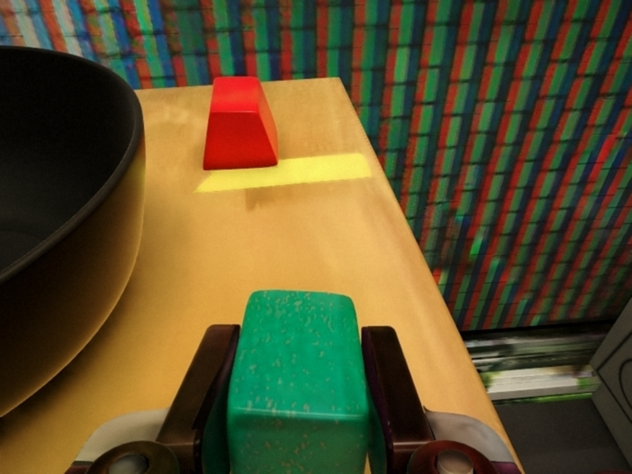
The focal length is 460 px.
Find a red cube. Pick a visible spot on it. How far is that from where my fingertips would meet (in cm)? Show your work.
Where the fingertips would meet: pixel (302, 362), depth: about 10.5 cm
Red cube: pixel (248, 110), depth: about 22.1 cm
Forward = object depth - fingertip depth = 22.1 - 10.5 = 11.6 cm
Right of the fingertips: about -2.9 cm
Down from the fingertips: about -8.9 cm
Total distance = sqrt(forward^2 + right^2 + down^2) = sqrt(11.6^2 + (-2.9)^2 + (-8.9)^2) = 14.9 cm
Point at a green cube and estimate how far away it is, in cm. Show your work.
Pixel: (293, 393)
Edge pixels: (229, 381), (366, 381)
Span in pixels = 366 - 229 = 137 px
Actual span: about 2.4 cm
Distance = focal length * actual span / span in pixels = 460 * 2.4 / 137 = 8.1 cm
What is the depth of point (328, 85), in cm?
31.9
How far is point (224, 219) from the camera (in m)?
0.212
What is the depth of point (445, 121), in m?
0.590
